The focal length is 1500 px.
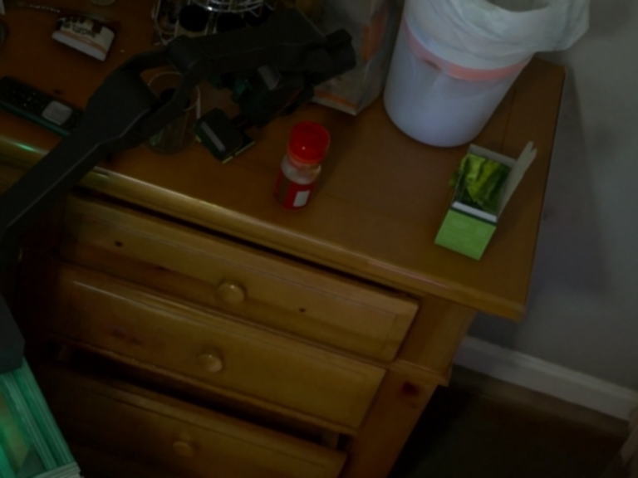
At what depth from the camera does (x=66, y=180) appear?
5.781ft

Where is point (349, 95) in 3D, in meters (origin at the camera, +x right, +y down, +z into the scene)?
(0.044, -0.210, 2.182)

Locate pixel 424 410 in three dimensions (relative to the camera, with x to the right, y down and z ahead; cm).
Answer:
(21.2, 34.3, 299.8)

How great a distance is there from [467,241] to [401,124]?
0.755ft

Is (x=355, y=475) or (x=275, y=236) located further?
(x=355, y=475)

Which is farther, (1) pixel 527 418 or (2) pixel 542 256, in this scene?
(1) pixel 527 418

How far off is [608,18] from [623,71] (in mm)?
112

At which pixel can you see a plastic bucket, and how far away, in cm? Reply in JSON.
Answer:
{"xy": [427, 101], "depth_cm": 213.6}

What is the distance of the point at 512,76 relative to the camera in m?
2.105

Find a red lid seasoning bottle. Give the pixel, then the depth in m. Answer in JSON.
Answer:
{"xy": [288, 182], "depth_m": 2.033}

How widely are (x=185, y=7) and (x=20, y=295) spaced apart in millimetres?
578

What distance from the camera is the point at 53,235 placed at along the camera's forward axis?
7.412 feet

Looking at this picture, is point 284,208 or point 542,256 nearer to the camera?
point 284,208

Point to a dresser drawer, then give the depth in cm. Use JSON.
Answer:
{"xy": [117, 324], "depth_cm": 239.9}

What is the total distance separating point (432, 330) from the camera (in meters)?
2.229

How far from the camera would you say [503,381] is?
3.093 m

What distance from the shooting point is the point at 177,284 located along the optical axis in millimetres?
2248

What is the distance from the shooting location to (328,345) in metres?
2.293

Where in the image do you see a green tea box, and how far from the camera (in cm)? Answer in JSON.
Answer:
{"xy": [482, 178], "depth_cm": 208.1}

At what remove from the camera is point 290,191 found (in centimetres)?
204.4

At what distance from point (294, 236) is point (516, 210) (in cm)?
34.2
